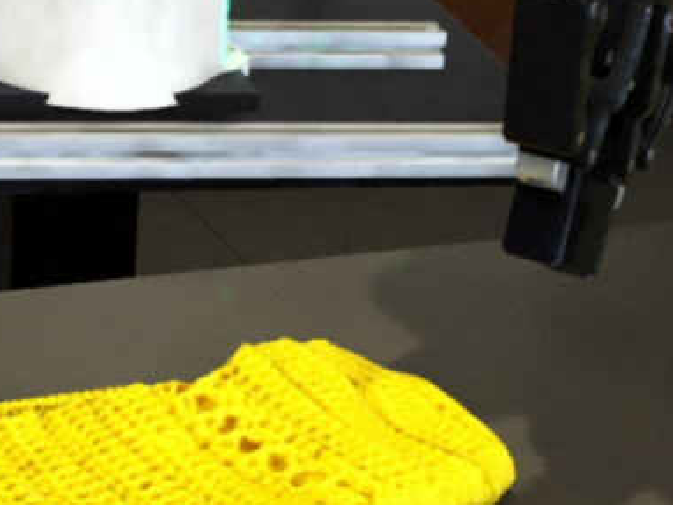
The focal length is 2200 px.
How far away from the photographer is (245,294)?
3.659ft

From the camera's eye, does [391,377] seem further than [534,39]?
Yes

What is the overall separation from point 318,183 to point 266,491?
1.470 ft

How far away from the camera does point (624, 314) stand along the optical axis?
3.720ft

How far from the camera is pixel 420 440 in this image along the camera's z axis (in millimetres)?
930

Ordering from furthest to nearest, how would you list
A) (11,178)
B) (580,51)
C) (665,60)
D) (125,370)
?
(11,178) > (125,370) > (665,60) > (580,51)

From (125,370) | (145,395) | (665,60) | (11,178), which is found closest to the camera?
(665,60)

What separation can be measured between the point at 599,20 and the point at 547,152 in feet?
0.175

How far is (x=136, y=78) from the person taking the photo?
1.256 m

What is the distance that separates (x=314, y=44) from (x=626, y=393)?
476 mm

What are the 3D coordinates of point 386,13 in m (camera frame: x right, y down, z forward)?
(0.036, -0.173, 1.591)

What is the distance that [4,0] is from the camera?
4.115 feet

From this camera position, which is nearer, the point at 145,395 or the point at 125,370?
the point at 145,395

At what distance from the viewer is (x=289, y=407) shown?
92.7 centimetres

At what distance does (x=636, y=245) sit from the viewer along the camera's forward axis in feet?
4.021

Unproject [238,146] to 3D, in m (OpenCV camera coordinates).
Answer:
(-0.055, -0.059, 1.243)

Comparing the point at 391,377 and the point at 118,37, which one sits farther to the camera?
the point at 118,37

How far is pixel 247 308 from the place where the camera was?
109.9 cm

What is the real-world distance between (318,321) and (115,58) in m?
0.241

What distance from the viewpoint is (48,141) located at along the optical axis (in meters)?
1.214

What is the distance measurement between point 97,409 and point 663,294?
0.366 metres

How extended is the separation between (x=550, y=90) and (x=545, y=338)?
0.338m

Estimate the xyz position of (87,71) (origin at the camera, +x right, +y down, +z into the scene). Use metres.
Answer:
(-0.140, -0.102, 1.248)
